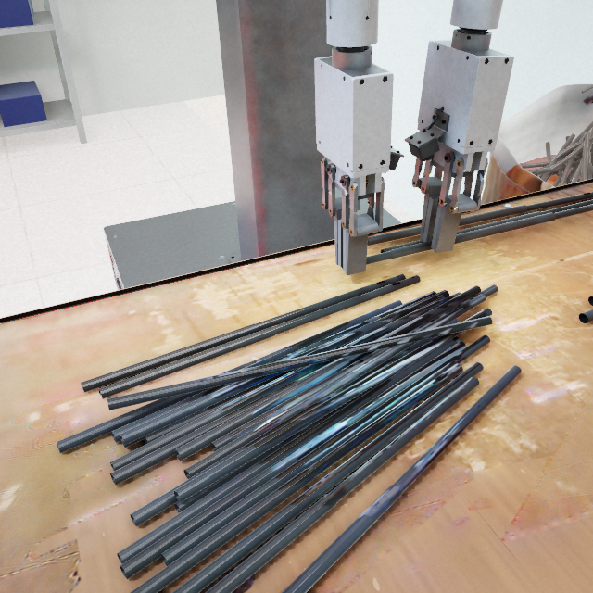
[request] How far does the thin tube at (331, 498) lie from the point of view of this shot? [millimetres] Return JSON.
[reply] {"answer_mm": 468}
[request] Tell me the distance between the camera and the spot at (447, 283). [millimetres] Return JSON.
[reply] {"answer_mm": 725}
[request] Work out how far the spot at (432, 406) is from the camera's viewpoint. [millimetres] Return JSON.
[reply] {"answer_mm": 549}
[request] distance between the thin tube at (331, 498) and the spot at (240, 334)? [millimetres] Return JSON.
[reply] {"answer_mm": 224}
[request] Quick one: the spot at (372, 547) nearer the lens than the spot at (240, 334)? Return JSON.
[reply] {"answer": true}
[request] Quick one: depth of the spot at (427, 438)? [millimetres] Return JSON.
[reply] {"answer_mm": 526}
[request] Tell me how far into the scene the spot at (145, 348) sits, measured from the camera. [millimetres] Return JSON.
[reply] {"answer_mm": 644}
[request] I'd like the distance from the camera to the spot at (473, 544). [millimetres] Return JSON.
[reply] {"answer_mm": 442}
